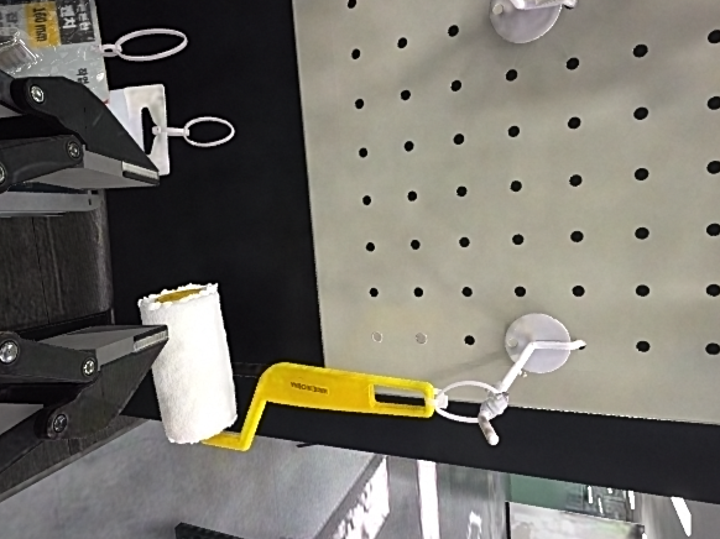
- farther of point [565, 223] and point [276, 186]: Point [276, 186]
- estimated depth of point [609, 376]: 245 millimetres
- depth of point [40, 105]: 102 millimetres
- point [207, 412] camera depth: 243 millimetres
- distance camera to point [587, 266]: 241 millimetres
- point [646, 80] z-depth: 221 millimetres
